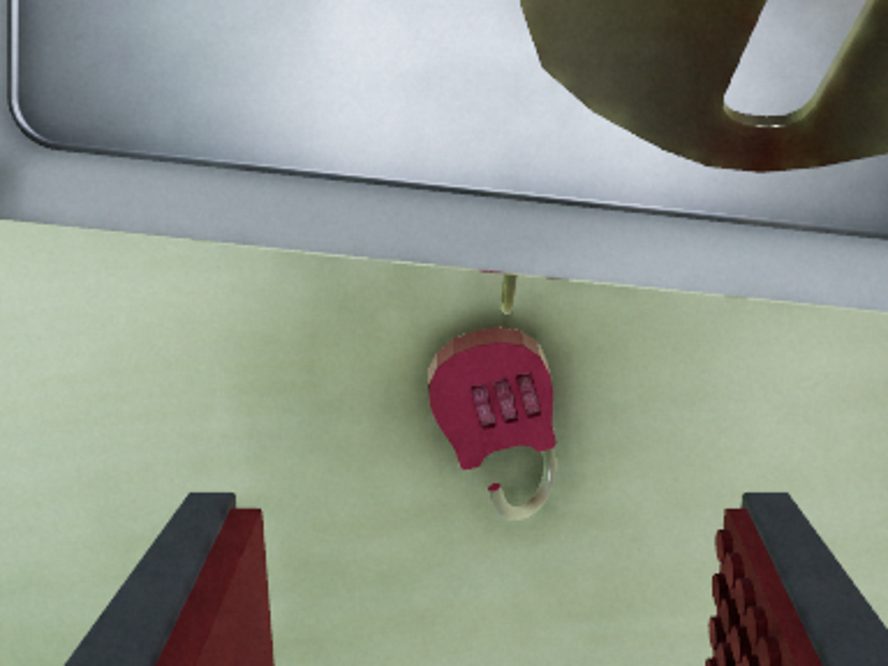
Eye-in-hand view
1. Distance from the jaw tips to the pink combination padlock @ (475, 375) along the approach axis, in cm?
12.6 cm.
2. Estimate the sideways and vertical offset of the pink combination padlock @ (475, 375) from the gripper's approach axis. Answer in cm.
0.3 cm to the left / 3.3 cm down.
